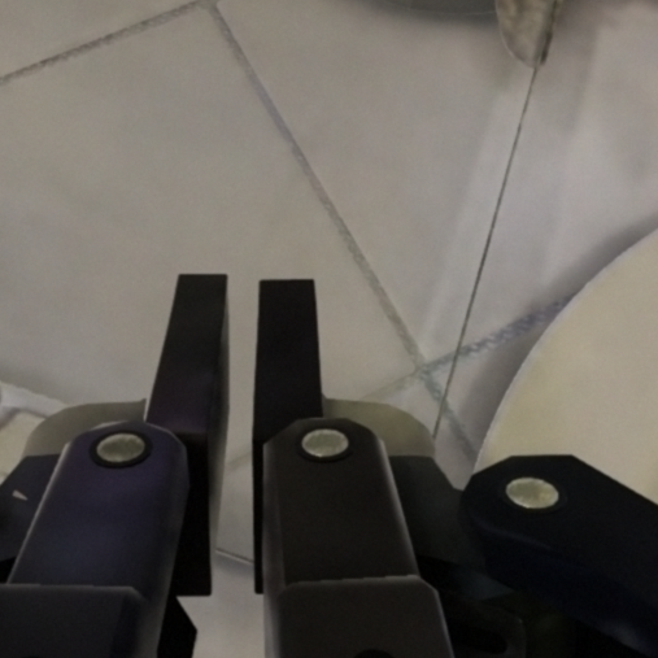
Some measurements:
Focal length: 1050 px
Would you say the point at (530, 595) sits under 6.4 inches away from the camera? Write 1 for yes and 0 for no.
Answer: 1
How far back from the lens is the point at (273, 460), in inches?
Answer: 3.8 inches
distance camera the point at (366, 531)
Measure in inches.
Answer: 3.5 inches
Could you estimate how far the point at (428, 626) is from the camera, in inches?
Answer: 2.9 inches
